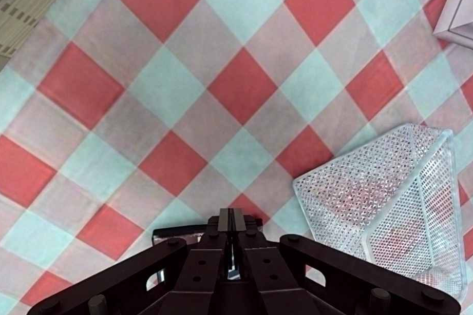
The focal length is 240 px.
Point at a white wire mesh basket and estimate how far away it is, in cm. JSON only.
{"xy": [451, 163], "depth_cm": 20.1}
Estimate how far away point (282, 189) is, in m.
0.22
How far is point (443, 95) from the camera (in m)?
0.22
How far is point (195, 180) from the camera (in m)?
0.20
